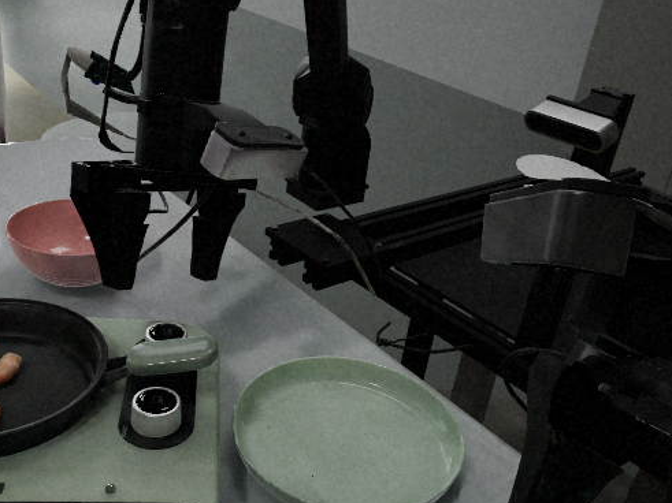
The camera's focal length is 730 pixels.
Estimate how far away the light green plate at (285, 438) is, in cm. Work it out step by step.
Physical size ≈ 18.0 cm
Opposite edges: (234, 440), (462, 440)
Apparent size = 462 − 234 = 228 px
Depth = focal length × physical size / apparent size = 730 × 18.0 / 228 = 57.6 cm
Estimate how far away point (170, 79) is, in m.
0.493
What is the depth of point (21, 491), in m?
0.431
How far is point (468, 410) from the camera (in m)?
1.073
